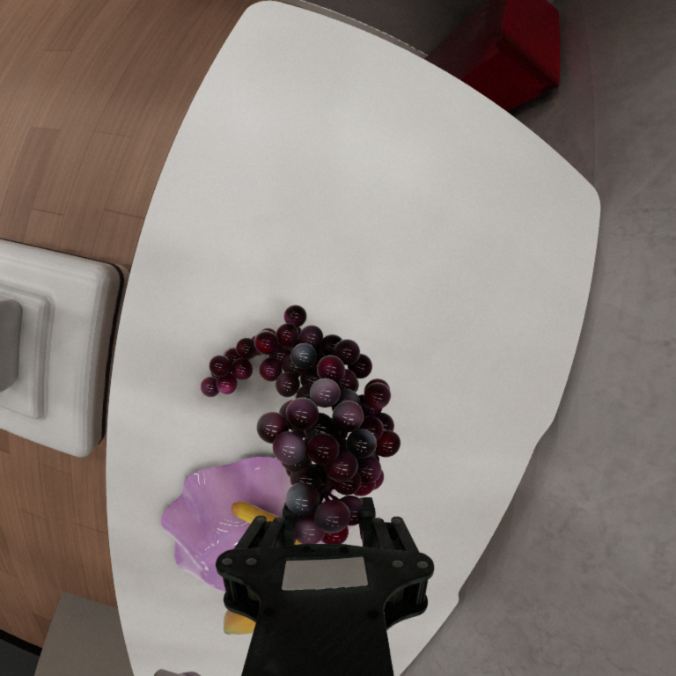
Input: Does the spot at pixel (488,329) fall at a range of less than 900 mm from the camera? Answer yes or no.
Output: Yes.
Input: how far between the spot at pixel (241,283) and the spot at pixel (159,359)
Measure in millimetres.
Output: 105 mm.
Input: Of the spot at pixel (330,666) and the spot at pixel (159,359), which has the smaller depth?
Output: The spot at pixel (330,666).
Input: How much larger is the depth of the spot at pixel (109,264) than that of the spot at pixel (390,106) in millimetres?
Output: 380 mm.
